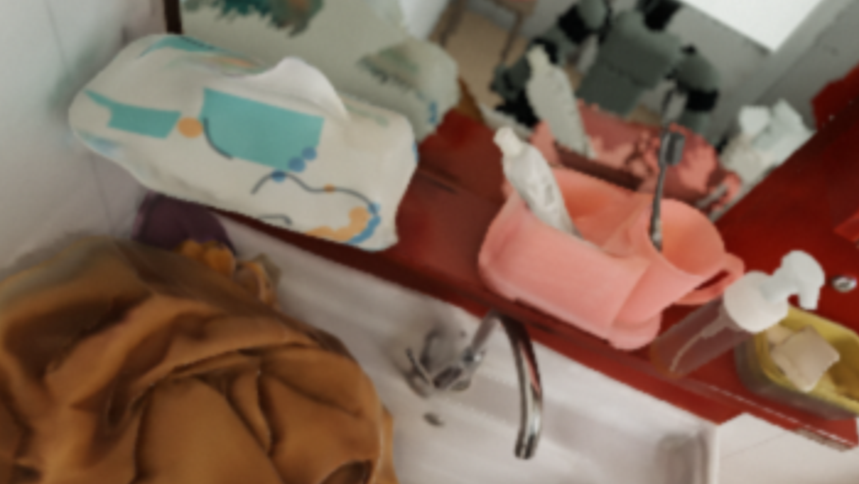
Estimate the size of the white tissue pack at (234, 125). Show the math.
Real size ≈ 26.6 cm
Endpoints: (86, 84), (411, 176)
Apparent size = √((411 − 86)² + (176 − 84)²) = 338 px
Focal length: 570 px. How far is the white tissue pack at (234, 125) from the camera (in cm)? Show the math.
Distance from the camera = focal length × real size ÷ apparent size = 570 × 26.6 ÷ 338 = 44.9 cm
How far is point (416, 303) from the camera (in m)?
0.745
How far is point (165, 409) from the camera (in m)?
0.476
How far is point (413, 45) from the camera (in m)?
0.467
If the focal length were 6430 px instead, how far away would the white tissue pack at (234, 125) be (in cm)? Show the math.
Distance from the camera = focal length × real size ÷ apparent size = 6430 × 26.6 ÷ 338 = 506.0 cm
